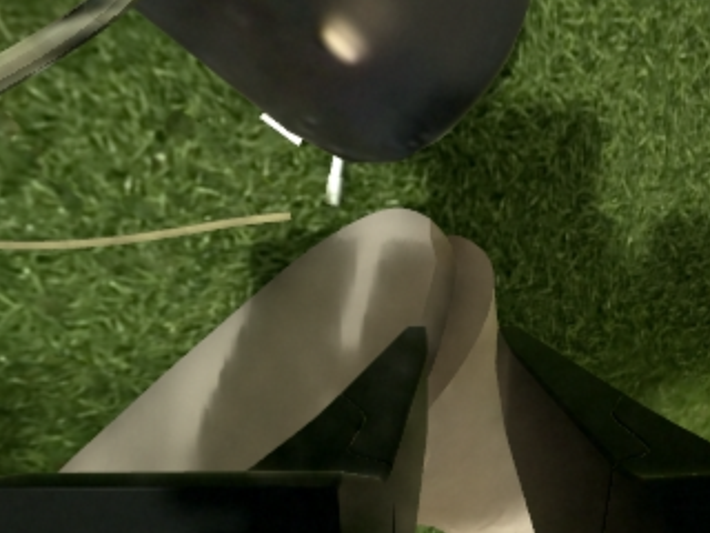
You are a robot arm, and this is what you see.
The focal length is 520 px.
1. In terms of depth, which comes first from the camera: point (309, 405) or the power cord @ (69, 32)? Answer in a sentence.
I'd say the power cord @ (69, 32).
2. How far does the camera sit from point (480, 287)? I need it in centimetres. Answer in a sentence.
Point (480, 287) sits about 14.3 centimeters away.
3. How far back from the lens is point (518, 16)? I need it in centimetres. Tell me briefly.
Depth: 15.3 centimeters.
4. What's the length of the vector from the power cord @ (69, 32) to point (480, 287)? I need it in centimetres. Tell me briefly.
Somewhere around 11.3 centimeters.
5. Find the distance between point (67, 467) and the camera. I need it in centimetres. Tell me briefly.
Around 20.3 centimeters.
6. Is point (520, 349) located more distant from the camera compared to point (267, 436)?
No.
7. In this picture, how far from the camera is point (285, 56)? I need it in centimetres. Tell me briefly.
Looks like 14.1 centimeters.
